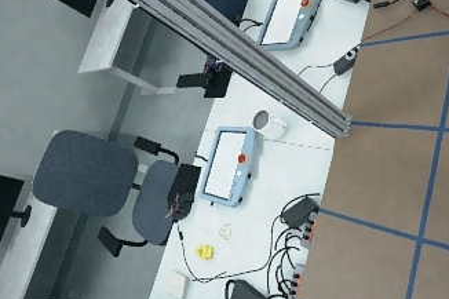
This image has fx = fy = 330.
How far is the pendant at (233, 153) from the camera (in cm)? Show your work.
Real size ≈ 29.8 cm
Edge pixels: (219, 203), (241, 126)
Apparent size = √((241 - 219)² + (203 - 126)²) = 80 px
Distance from the camera = focal length × real size / apparent size = 330 × 29.8 / 80 = 122.9 cm
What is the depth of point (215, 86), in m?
1.522
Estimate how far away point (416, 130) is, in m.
0.772
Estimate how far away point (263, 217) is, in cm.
109.4
